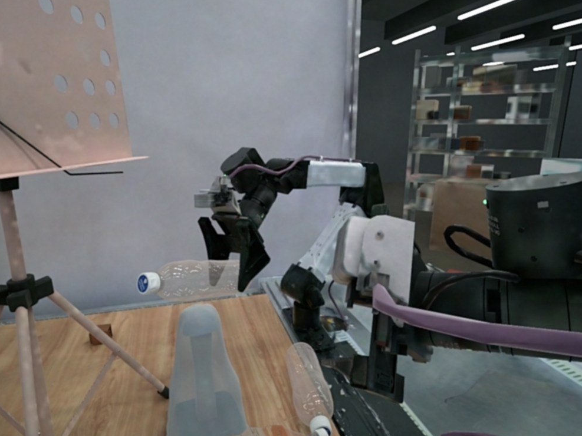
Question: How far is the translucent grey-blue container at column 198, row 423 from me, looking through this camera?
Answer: 51.9 centimeters

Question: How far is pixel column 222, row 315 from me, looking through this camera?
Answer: 96.2 centimeters

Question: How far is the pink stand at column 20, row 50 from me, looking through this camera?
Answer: 43.3 centimeters

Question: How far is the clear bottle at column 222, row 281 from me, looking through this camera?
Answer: 61.8 centimeters

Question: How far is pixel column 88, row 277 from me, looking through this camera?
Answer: 104.4 centimeters

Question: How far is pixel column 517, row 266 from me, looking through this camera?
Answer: 23.8 centimeters

